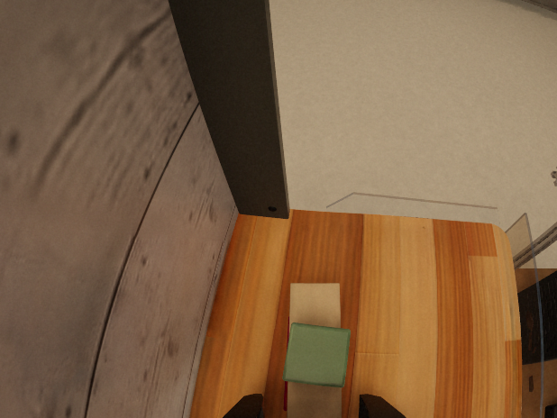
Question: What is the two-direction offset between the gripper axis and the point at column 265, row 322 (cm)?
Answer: To center the point at column 265, row 322 on the tool axis, the gripper moves 3.1 centimetres to the left and 3.6 centimetres up.

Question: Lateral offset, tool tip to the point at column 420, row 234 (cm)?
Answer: The lateral offset of the point at column 420, row 234 from the gripper fingertips is 9.2 centimetres to the right.

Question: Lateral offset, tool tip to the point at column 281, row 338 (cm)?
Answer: The lateral offset of the point at column 281, row 338 from the gripper fingertips is 2.0 centimetres to the left.

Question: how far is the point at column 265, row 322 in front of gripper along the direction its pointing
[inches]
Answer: In the pointing direction, the distance still to close between the jaws and the point at column 265, row 322 is 2.5 inches.

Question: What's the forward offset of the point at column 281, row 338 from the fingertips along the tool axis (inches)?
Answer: Ignoring sideways offset, the point at column 281, row 338 is ahead of the fingertips along the gripper's axis by 2.2 inches.

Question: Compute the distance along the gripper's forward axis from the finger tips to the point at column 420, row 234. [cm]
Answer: Projected onto the approach axis, the distance from the fingertips to the point at column 420, row 234 comes to 9.0 centimetres.

